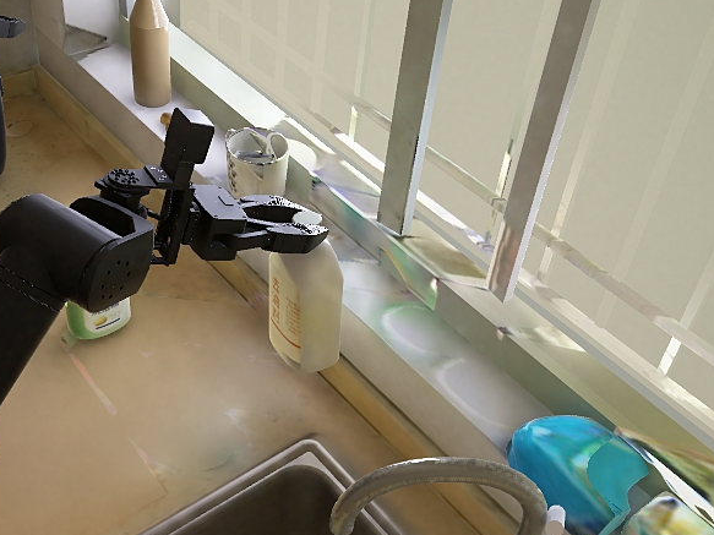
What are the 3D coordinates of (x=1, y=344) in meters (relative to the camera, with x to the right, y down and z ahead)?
(-0.327, 0.071, 0.831)

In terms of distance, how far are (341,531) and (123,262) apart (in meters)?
0.322

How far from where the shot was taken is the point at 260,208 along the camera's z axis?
107.8cm

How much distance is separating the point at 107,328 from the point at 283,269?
1.196ft

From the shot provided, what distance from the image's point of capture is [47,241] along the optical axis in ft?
2.752

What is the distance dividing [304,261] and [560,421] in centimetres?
35.4

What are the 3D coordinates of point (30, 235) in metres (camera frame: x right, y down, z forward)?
(-0.306, -0.030, 0.844)

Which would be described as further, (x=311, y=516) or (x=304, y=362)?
(x=311, y=516)

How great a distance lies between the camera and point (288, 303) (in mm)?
1124

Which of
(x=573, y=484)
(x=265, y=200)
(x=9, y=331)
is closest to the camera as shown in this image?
(x=9, y=331)

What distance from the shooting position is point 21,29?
1401 mm

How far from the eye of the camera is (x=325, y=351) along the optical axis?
3.821 ft

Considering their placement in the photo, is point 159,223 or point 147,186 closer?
point 147,186

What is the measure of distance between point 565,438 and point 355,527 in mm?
318

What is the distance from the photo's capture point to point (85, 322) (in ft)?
4.285

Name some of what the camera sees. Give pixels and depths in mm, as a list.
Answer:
- tan bottle [154, 56]: 1500 mm
- steel tap [533, 530]: 820 mm

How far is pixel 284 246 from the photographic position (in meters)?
1.040

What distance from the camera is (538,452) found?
3.342 ft
